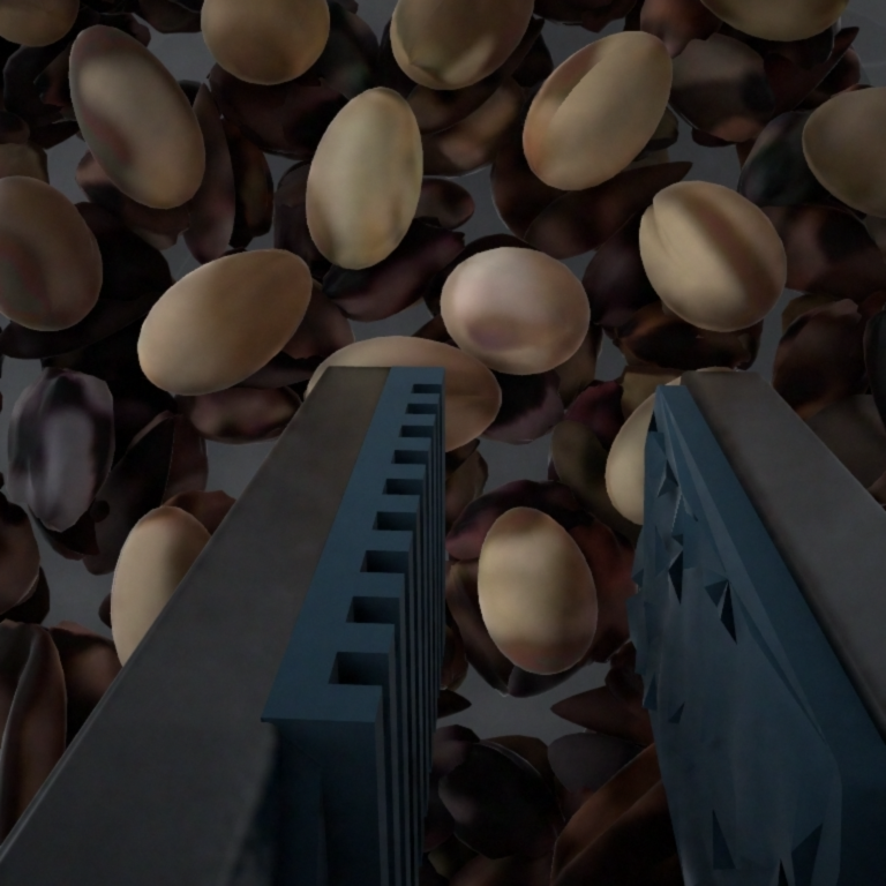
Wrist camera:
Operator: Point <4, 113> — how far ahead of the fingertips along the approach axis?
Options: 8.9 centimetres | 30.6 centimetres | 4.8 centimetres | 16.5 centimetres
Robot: 4.8 centimetres
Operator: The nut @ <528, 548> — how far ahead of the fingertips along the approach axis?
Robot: 1.2 centimetres
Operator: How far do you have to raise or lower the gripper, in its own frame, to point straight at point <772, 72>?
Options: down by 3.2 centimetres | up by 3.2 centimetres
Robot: up by 3.2 centimetres
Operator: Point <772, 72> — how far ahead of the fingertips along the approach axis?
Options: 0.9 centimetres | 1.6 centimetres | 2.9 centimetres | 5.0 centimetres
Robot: 5.0 centimetres
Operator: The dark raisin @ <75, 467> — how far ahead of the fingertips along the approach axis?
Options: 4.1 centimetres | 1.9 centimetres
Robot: 1.9 centimetres
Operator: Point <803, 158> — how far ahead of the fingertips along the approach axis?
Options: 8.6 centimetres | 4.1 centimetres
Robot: 4.1 centimetres
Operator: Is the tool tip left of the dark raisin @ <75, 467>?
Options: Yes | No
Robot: No
